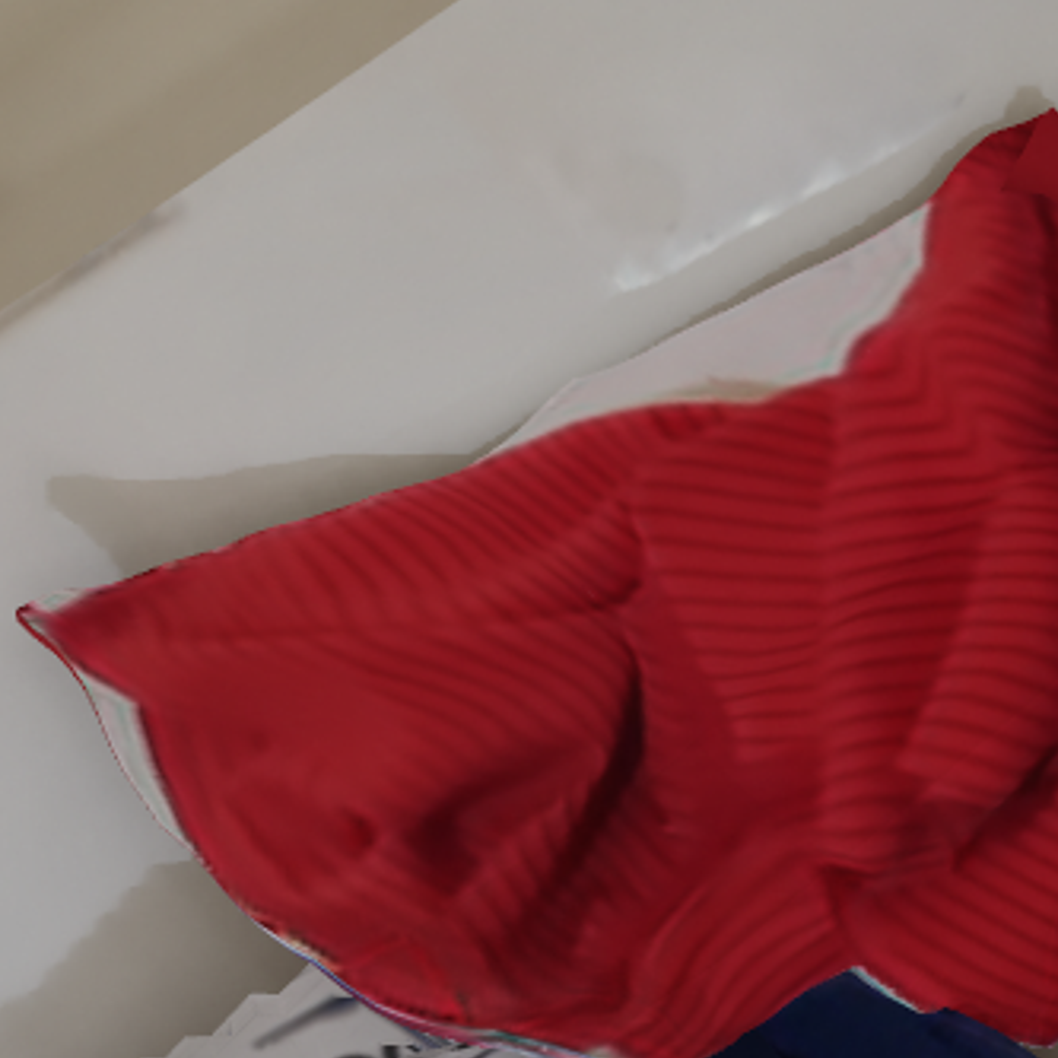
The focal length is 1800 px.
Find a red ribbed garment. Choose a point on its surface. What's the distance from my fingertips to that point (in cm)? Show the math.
Where the fingertips would meet: at (704, 568), depth ≈ 10.6 cm
Red ribbed garment: at (1008, 497), depth ≈ 32.9 cm
Ahead = object depth − fingertip depth = 32.9 − 10.6 = 22.3 cm
Right of the fingertips ≈ 4.9 cm
Down from the fingertips ≈ -2.0 cm
Total distance = √(ahead² + right² + down²) = √(22.3² + 4.9² + (-2.0)²) = 22.9 cm
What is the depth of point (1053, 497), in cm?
32.5
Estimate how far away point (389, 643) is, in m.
0.32
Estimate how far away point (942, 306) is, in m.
0.35
